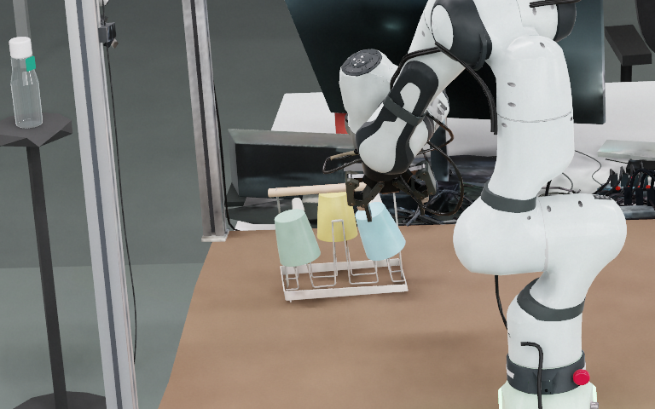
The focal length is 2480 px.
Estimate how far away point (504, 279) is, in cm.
446.6
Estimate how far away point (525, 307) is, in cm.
367.6
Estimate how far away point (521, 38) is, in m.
3.571
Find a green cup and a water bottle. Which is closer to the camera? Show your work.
Green cup: at (292, 226), depth ~ 436.2 cm
Water bottle: at (26, 77), depth ~ 546.8 cm
Depths: 436.2 < 546.8
Closer: green cup
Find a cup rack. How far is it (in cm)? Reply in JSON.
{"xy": [316, 267], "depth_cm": 455.4}
